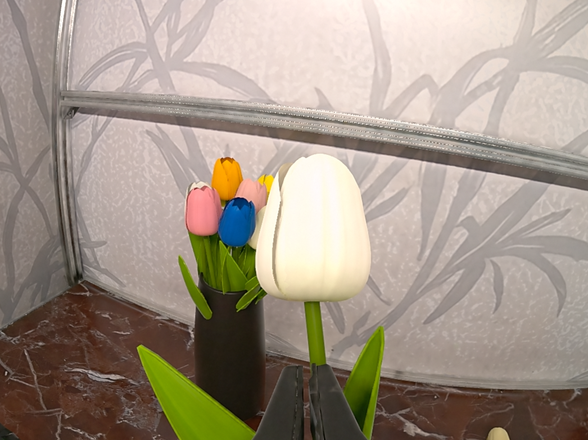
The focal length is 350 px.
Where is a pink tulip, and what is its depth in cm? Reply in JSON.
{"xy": [200, 200], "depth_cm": 29.5}
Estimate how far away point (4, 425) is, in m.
0.25
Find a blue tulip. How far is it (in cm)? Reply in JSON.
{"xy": [233, 225], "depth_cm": 28.9}
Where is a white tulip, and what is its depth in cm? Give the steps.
Pixel: (292, 245)
Edge pixels: (256, 250), (368, 278)
Size in pixels = sqrt((368 - 256)^2 + (278 - 250)^2) = 115 px
Actual size: about 3.1 cm
Distance = focal length * actual size / size in pixels = 350 * 3.1 / 115 = 9.4 cm
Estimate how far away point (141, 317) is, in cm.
55.7
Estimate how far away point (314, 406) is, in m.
0.07
